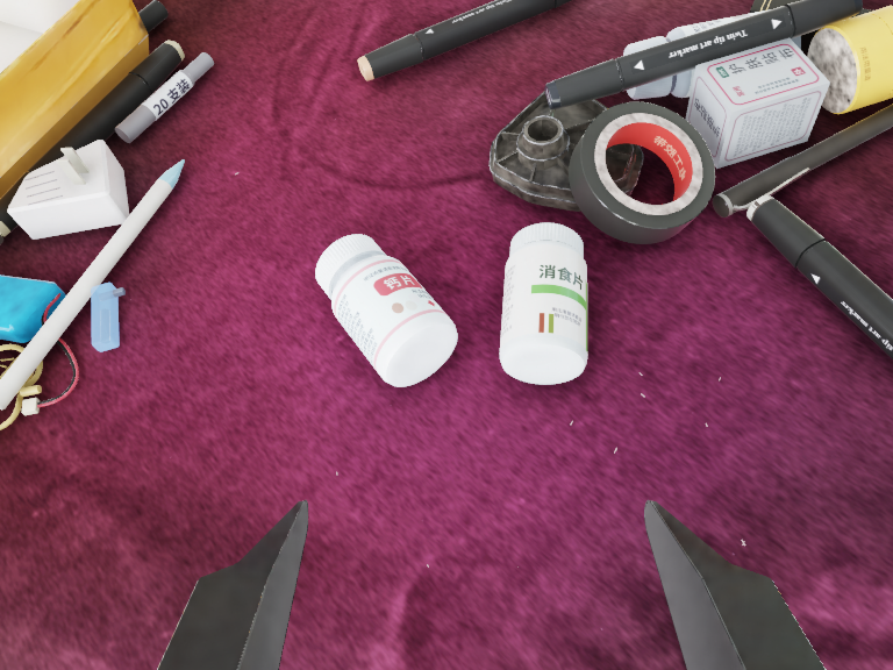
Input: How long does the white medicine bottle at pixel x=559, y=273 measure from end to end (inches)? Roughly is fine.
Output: 2
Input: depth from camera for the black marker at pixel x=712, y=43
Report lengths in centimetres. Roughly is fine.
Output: 33
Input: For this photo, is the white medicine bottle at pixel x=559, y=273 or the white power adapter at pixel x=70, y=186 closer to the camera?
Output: white medicine bottle
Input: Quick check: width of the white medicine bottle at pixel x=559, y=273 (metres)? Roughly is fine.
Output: 0.03
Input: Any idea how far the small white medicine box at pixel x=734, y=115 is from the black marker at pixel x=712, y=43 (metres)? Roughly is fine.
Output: 0.04
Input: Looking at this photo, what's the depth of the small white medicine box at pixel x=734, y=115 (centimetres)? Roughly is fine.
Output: 32
